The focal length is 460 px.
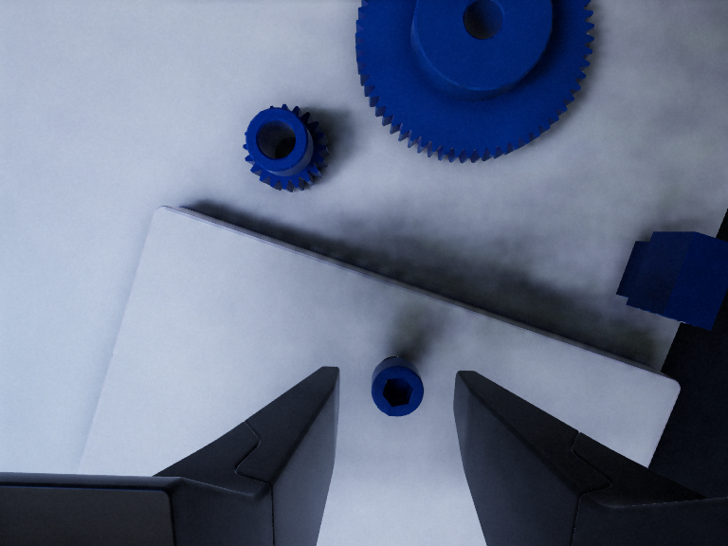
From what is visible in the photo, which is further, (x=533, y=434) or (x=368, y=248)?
(x=368, y=248)

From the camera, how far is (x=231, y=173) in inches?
5.25

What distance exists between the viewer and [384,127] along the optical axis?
0.431 ft

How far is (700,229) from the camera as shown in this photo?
0.133m

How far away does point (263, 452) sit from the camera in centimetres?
6.1

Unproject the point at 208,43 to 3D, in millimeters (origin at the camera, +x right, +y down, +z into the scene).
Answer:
(-44, -66, 130)

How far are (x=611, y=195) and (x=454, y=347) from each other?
0.064 metres

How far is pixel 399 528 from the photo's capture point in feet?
0.421

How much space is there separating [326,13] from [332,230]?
0.061 meters

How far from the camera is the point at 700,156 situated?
13.1cm

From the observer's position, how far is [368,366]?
12.4cm

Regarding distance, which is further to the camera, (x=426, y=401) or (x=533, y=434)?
(x=426, y=401)

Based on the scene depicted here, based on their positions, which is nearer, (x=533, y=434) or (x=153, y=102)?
(x=533, y=434)

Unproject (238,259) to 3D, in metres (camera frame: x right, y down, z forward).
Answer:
(-0.034, -0.004, 0.122)

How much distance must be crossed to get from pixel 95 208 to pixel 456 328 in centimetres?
11.0

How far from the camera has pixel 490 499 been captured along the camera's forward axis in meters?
0.080

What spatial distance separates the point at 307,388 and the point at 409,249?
60 mm
